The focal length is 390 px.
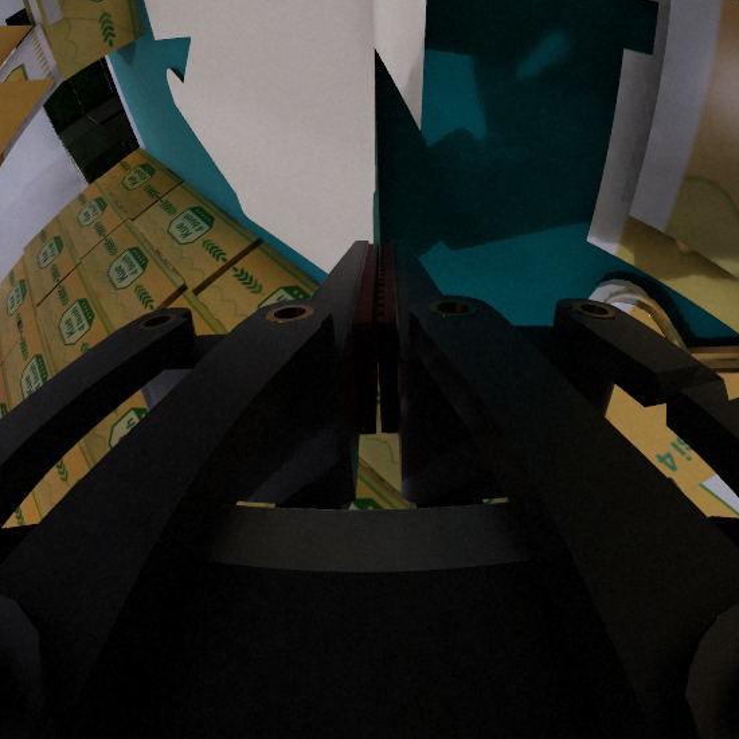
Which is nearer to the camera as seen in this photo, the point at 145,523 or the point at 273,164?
the point at 145,523

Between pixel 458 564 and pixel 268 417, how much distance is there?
0.020 m

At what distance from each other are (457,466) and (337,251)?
16.6cm

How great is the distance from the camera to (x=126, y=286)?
0.898 ft

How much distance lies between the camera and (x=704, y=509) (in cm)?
10.0

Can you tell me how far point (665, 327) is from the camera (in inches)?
3.06

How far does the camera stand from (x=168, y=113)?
240 millimetres

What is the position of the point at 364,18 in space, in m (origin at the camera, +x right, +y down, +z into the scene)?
(-0.004, -0.103, 0.080)

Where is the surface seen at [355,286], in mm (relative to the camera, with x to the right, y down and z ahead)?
(-3, -16, 72)

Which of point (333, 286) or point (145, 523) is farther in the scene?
point (333, 286)

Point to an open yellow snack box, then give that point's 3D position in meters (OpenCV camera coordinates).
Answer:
(116, 35), at (-0.183, -0.228, 0.154)

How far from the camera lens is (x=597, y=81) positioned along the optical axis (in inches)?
2.22

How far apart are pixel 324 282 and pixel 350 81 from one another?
0.275ft

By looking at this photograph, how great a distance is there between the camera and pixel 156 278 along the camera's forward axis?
10.77 inches

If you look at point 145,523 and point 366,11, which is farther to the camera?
point 366,11

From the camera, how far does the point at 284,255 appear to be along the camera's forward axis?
0.890 ft

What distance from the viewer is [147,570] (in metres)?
0.016

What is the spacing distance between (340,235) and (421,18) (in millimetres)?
144
